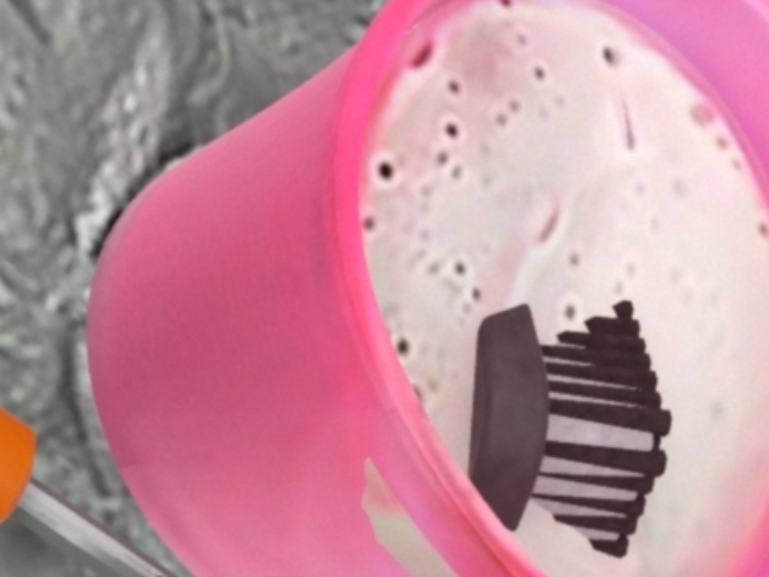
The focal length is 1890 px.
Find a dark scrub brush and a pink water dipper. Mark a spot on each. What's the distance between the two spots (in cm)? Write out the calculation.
Dark scrub brush: pixel (539, 402), depth: about 33.7 cm
Pink water dipper: pixel (266, 267), depth: about 33.9 cm
Difference in the image plane: about 5.4 cm
Depth difference = 33.9 - 33.7 = 0.2 cm
Total distance = sqrt(difference in the image plane^2 + depth difference^2) = sqrt(5.4^2 + 0.2^2) = 5.4 cm
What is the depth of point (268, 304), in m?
0.34
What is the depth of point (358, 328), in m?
0.31
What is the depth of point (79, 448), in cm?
40.3
